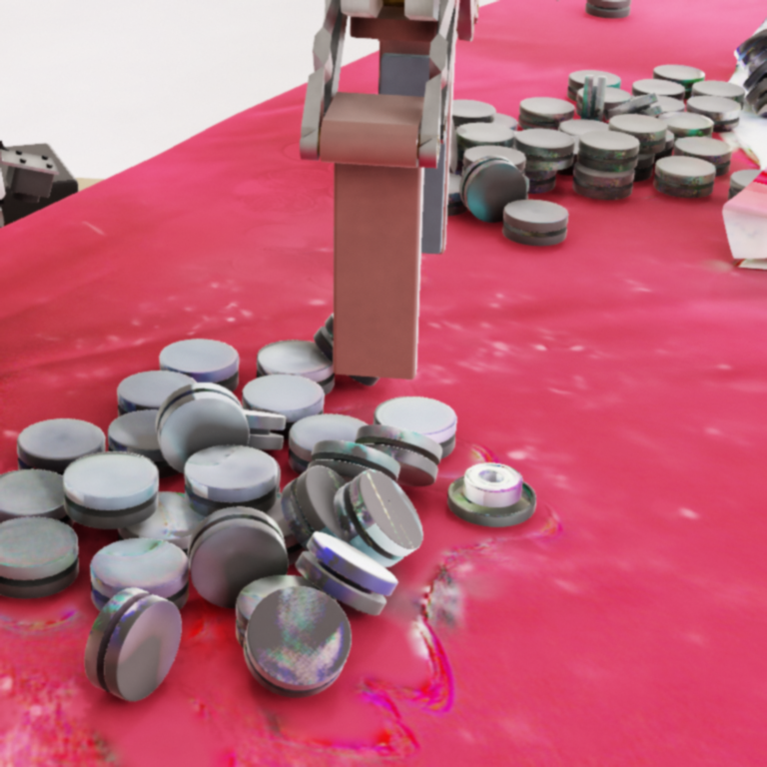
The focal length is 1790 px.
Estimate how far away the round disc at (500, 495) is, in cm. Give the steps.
Actual span ~ 3.4 cm
Endpoints: (447, 495), (536, 495)
Apparent span = 536 - 447 = 89 px
Depth = focal length * actual span / apparent span = 1790 * 3.4 / 89 = 68.4 cm
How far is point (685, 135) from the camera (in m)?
1.050
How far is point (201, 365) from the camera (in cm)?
74.3
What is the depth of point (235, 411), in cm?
65.1
